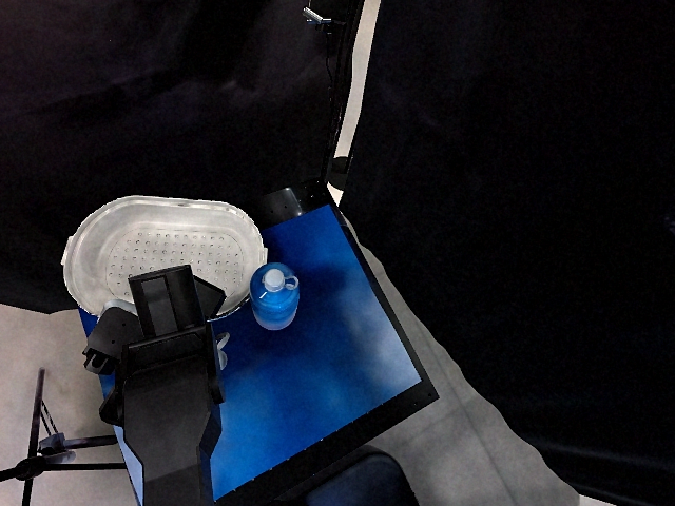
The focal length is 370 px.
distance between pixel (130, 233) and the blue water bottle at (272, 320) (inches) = 13
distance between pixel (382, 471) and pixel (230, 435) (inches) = 26
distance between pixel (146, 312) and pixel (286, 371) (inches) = 14
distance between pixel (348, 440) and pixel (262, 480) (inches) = 6
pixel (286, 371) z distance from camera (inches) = 25
